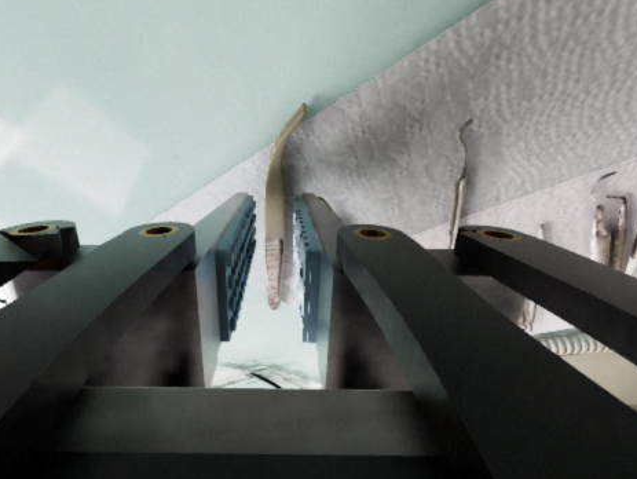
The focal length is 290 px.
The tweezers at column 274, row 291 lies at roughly 18.8 cm from the camera.
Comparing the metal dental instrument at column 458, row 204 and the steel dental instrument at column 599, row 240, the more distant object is the steel dental instrument.
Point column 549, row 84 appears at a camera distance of 9.8 cm.
